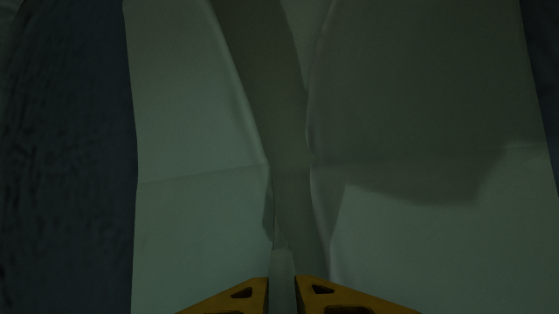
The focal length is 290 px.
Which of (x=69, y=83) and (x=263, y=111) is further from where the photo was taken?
(x=69, y=83)

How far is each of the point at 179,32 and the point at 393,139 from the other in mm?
107

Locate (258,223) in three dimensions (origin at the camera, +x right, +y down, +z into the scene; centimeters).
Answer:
(-0.8, 2.6, 11.1)

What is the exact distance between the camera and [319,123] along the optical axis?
134 millimetres

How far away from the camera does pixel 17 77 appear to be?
0.194 meters

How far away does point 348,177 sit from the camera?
0.416ft

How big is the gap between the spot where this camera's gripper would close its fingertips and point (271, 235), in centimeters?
2.1

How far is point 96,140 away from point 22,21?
0.108m

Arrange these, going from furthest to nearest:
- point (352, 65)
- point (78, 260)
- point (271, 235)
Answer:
point (78, 260) → point (352, 65) → point (271, 235)

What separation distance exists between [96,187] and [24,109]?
0.079m

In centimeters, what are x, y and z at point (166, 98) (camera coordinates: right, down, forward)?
(-5.4, -2.8, 13.9)

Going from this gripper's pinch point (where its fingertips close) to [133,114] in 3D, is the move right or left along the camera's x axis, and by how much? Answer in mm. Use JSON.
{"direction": "left", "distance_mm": 87}

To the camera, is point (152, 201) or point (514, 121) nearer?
point (514, 121)

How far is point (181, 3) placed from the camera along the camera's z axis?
0.130 m

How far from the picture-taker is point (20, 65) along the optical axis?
195 millimetres

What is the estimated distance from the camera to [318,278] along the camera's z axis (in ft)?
0.275

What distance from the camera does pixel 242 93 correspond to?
11.5cm

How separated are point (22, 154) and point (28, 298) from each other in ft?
0.288

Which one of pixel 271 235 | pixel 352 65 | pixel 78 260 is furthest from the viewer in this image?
pixel 78 260

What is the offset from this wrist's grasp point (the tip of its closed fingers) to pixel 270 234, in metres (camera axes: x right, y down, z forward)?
(-0.004, -0.013, 0.016)

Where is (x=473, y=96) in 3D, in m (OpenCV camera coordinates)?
(0.077, -0.024, 0.114)

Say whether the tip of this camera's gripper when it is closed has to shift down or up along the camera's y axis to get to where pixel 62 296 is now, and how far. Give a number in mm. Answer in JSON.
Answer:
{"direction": "down", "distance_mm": 37}

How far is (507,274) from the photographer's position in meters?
0.103

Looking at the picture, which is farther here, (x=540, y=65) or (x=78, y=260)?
(x=78, y=260)

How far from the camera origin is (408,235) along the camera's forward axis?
11.4 centimetres

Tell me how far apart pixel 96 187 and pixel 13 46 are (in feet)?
0.402
